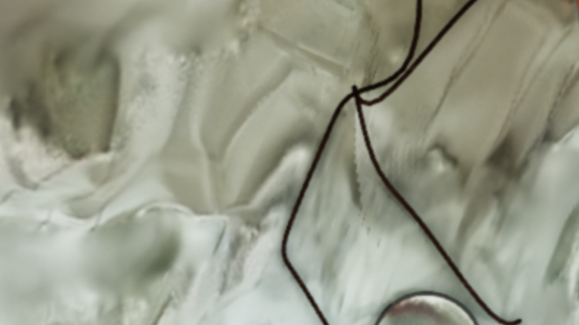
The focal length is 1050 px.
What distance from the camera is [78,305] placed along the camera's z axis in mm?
867

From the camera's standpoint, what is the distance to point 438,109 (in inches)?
34.67

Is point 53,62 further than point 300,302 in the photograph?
No

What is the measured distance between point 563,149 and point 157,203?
35.6 cm

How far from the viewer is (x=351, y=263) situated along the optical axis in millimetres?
917

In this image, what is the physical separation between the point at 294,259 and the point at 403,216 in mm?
106

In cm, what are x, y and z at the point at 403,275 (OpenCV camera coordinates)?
(10.0, 9.9, 91.9)

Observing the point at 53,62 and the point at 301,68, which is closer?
the point at 53,62

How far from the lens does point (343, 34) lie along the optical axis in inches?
33.69

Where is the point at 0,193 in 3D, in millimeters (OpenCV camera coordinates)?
(-217, 23, 805)

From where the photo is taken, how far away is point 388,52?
862mm

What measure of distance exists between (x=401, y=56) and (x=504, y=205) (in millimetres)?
154

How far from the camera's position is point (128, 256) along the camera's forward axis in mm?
945

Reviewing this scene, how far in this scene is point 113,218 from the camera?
90.5 cm

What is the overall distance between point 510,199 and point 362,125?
0.142 metres

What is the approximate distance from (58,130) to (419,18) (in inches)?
11.10

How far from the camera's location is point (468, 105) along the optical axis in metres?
0.877

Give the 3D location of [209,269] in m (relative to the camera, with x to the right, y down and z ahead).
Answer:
(-0.071, 0.095, 0.934)

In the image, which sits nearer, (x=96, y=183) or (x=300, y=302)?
(x=96, y=183)

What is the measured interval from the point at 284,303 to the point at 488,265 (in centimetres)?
18.5

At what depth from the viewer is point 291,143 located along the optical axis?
3.045 feet
